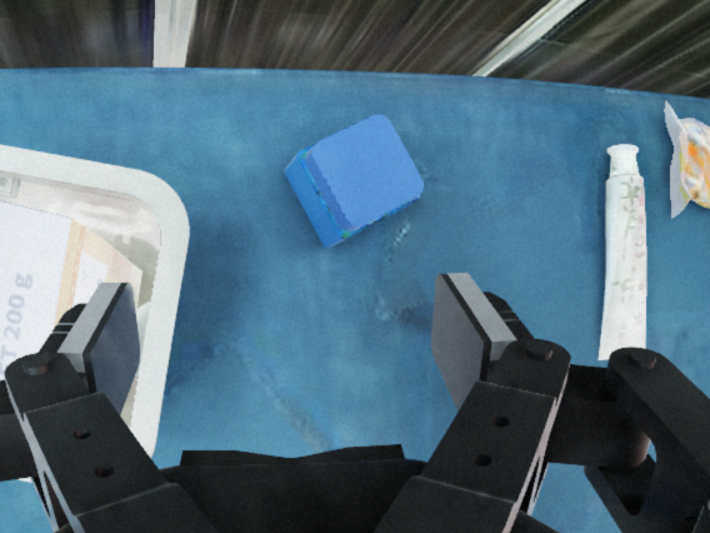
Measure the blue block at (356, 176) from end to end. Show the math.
Actual size ≈ 8.3 cm
Endpoints: (302, 206), (406, 150)
Size in pixels = √((406 - 302)² + (206 - 150)²) = 118 px
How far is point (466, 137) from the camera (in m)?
0.495
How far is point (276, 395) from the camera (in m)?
0.434
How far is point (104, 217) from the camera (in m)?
0.373
